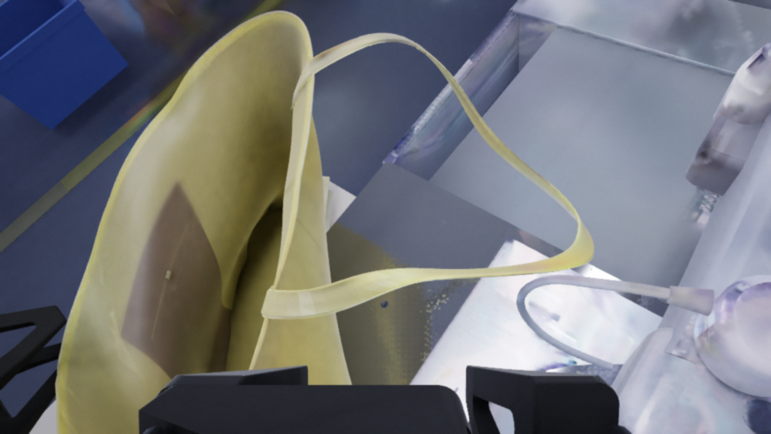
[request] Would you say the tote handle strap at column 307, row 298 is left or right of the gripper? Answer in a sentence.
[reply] The lateral correction needed for the tote handle strap at column 307, row 298 is to the left.
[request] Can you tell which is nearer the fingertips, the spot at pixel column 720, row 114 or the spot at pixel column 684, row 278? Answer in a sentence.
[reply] For the spot at pixel column 720, row 114 versus the spot at pixel column 684, row 278, the item nearer the tool tip is the spot at pixel column 684, row 278.
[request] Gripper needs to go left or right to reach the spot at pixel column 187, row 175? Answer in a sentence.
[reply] Horizontally, the spot at pixel column 187, row 175 is offset from the gripper to the left.
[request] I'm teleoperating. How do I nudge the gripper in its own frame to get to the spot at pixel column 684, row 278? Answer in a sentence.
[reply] The hand-frame displacement from the fingertips to the spot at pixel column 684, row 278 is 199 mm right, 11 mm up and 132 mm forward.
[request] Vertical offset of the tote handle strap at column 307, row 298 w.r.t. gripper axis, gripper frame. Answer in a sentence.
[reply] The up/down offset of the tote handle strap at column 307, row 298 from the tool axis, in the gripper's own frame, is 12 mm up.
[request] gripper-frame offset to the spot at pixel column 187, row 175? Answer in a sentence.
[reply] In the tool frame, the offset from the fingertips to the spot at pixel column 187, row 175 is 185 mm left, 78 mm up and 263 mm forward.
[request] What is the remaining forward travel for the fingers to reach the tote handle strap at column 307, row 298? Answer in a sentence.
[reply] The axial distance from the jaws to the tote handle strap at column 307, row 298 is 77 mm.
